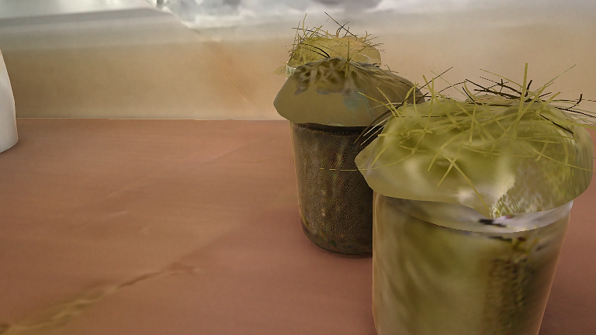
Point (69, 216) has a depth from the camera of 372 millimeters.
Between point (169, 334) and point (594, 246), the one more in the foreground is point (169, 334).
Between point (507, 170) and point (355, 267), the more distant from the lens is point (355, 267).
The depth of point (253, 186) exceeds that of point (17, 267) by 88 millimeters.
